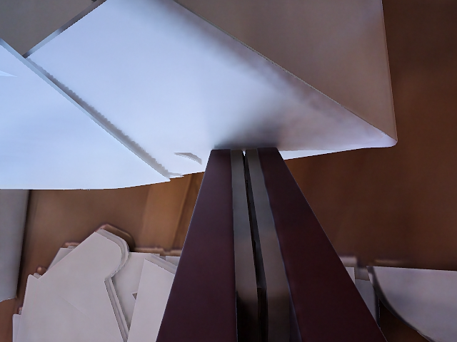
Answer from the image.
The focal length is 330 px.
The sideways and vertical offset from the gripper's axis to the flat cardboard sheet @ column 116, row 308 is 0.08 meters to the left and 0.16 meters down.
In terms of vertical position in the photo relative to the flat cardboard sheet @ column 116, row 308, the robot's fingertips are further up.
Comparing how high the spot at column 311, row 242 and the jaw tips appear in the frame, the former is lower.
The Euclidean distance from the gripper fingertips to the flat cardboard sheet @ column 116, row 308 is 0.21 meters.
